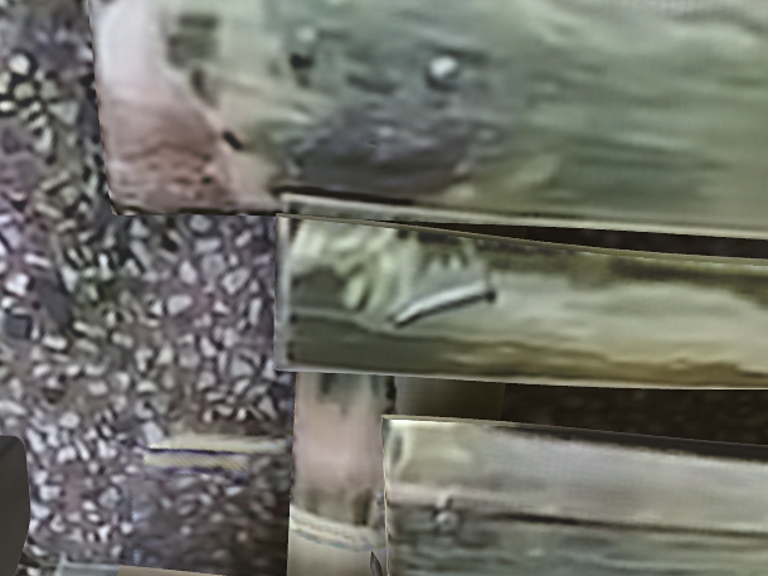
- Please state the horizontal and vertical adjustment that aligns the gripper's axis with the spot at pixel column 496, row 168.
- right by 10 millimetres / up by 23 millimetres
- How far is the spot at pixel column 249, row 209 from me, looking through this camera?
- about 154 millimetres
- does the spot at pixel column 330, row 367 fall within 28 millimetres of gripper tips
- nope
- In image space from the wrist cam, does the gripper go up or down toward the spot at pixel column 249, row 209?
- up
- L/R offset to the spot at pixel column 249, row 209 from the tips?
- left by 25 millimetres
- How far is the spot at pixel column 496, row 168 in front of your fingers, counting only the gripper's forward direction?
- about 50 millimetres
